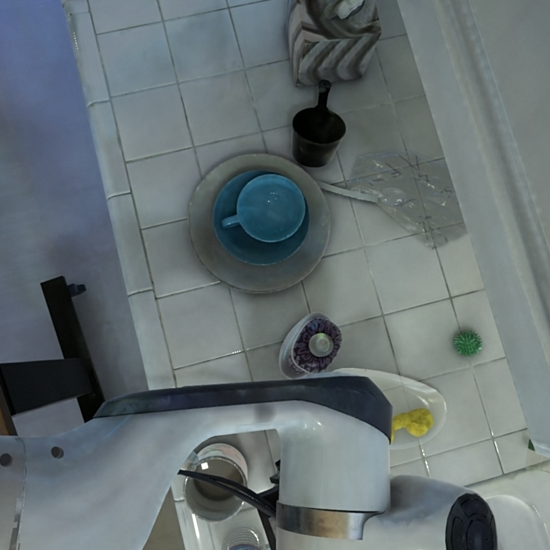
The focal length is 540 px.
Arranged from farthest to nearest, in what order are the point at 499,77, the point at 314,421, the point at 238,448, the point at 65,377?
the point at 65,377 → the point at 238,448 → the point at 314,421 → the point at 499,77

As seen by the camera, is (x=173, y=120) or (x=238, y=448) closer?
(x=238, y=448)

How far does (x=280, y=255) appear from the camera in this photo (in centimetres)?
80.9

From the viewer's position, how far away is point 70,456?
327mm

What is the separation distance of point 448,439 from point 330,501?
462 mm

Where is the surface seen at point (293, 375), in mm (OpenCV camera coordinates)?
(24, 134, 713)

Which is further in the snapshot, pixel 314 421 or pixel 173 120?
pixel 173 120

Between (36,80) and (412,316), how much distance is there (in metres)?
1.58

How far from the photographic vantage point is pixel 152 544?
1627 mm

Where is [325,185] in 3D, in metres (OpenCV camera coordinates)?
(0.080, -0.142, 0.854)

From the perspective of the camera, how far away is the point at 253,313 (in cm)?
83.0

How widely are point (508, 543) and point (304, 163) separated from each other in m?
0.74

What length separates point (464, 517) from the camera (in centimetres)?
42.4

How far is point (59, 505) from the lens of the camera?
0.994 ft

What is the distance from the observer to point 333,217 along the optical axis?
2.818 ft

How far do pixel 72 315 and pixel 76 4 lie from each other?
0.97 metres

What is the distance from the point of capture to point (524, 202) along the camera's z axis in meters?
0.30
